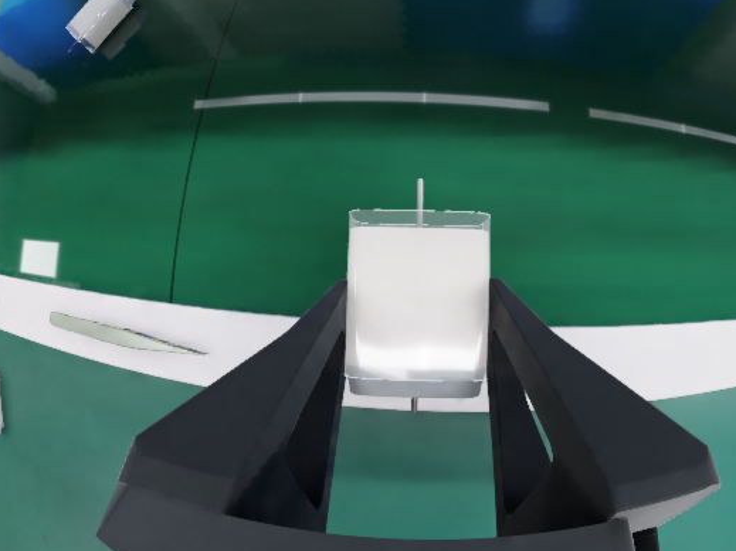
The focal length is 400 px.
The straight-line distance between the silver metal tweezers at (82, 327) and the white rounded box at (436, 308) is 20.5 cm.
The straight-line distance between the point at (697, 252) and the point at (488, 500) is 17.2 cm.
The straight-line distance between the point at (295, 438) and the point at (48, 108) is 31.5 cm.
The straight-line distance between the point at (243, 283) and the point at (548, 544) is 17.9 cm.
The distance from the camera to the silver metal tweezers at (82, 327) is 19.1 cm.
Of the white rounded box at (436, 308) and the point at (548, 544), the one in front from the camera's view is the point at (548, 544).
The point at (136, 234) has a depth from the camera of 20.2 cm.
